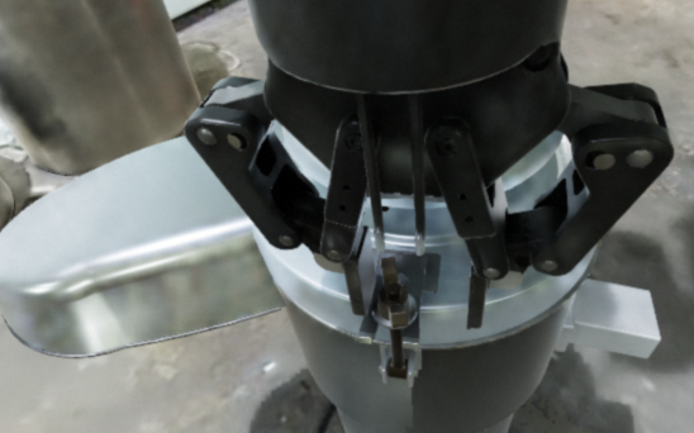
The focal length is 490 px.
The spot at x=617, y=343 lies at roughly 357 millimeters from the camera.
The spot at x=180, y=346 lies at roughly 722 millimeters from the camera.
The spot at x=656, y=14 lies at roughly 1243 millimeters from the camera.
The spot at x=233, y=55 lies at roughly 1335 millimeters from the camera.
